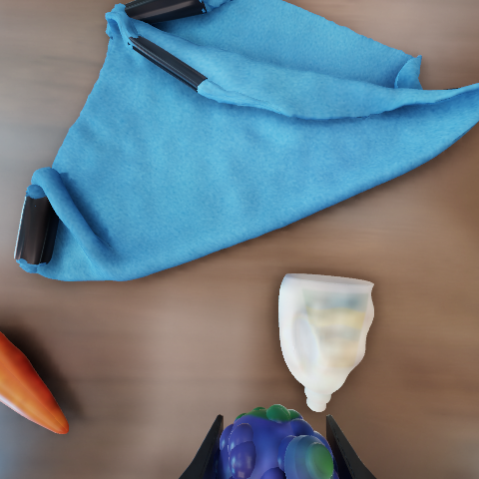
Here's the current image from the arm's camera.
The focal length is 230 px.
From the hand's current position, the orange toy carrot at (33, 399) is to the left.
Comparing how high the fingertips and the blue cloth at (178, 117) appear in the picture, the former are lower.
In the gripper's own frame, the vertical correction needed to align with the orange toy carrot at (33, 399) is 0.6 inches down.
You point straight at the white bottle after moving 1.0 inches to the right and 1.5 inches up.
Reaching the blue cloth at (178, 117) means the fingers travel 2.5 inches to the left, 7.1 inches up and 0.9 inches forward.
